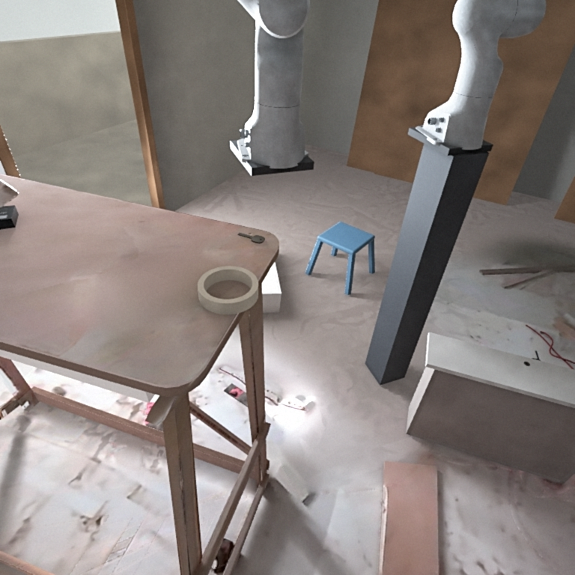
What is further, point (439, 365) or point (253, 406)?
point (439, 365)

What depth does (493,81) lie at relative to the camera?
3.532 ft

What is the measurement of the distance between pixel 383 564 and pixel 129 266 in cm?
126.0

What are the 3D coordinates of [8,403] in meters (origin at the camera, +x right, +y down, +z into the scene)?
(-1.132, 0.469, 1.586)

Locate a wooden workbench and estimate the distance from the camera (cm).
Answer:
(134,307), 57.7 cm

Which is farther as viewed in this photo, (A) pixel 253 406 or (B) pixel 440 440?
(B) pixel 440 440

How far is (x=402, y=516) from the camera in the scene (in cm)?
138.5

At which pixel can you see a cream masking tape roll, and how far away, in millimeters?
[210, 303], 568 millimeters

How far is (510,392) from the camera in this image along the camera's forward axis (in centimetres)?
134.6

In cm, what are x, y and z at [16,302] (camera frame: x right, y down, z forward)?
(-39.6, 2.2, 57.1)

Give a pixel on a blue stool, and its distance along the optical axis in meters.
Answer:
[356,236], 2.357 meters

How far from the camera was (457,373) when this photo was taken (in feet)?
4.413

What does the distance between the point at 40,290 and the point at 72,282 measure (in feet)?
0.146

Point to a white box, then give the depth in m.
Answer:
(513, 391), 1.312 m

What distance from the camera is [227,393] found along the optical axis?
1770 millimetres

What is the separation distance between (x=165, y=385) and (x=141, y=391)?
0.061 metres

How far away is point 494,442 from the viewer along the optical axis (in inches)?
59.76

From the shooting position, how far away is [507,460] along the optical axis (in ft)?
5.100

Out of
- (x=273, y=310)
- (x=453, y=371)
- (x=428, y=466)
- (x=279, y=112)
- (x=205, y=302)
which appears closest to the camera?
(x=205, y=302)

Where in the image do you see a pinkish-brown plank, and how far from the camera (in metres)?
[407, 484], 1.477 metres

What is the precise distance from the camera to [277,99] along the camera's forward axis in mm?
896

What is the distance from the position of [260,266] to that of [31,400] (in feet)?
4.948
